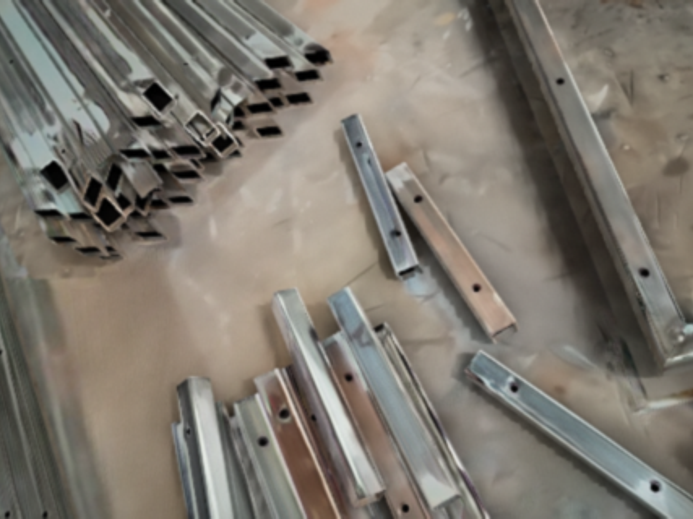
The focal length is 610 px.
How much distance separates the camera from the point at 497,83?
413mm

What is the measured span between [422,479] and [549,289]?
0.421 feet

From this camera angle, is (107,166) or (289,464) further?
(107,166)

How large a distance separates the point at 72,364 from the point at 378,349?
23.6 cm

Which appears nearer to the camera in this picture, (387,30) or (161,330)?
(161,330)

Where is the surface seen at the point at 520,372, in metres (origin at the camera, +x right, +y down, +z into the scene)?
(0.094, 0.061, 0.327)

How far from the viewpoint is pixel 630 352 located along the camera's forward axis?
313 mm

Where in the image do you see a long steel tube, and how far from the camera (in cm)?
(148,28), 46.1 cm

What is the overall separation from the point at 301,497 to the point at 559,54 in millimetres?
290

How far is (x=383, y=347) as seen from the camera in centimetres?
34.2

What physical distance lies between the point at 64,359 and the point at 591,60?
41.6cm

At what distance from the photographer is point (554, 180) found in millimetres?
368

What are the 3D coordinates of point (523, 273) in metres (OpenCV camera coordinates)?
(0.102, 0.008, 0.349)

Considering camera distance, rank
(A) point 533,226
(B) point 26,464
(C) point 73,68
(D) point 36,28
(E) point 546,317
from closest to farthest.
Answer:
(E) point 546,317
(A) point 533,226
(B) point 26,464
(C) point 73,68
(D) point 36,28

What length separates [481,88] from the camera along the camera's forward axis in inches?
16.34

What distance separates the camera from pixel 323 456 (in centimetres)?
31.3

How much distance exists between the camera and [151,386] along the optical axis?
1.316 ft

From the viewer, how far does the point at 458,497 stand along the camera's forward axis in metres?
0.295

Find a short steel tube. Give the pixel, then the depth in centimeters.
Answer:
(486, 305), 33.2 centimeters
